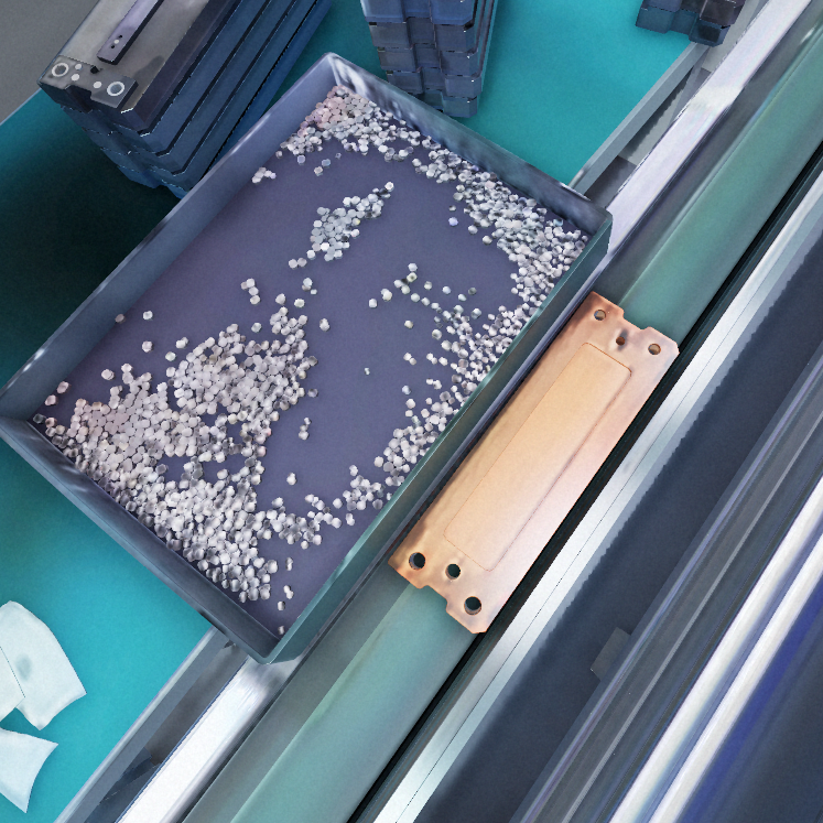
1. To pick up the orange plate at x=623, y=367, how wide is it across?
5.3 cm, roughly.
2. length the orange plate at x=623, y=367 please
Around 15.9 cm, longest side.
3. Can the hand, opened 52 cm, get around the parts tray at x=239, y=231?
yes
